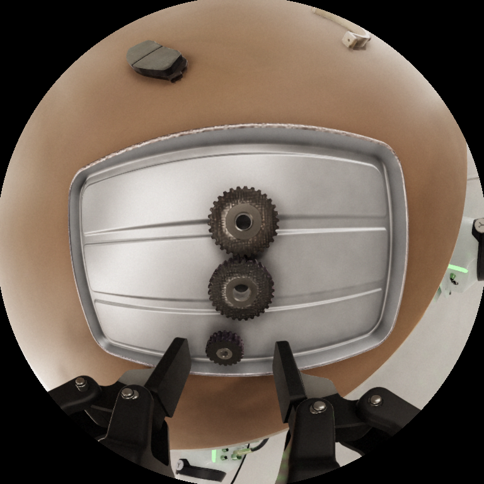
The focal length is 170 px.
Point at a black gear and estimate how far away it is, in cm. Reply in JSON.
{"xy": [227, 292], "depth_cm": 7.7}
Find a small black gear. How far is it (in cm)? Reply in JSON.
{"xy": [223, 343], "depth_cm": 8.1}
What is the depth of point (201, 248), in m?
0.087
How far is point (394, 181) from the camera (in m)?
0.078
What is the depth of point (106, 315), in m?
0.090
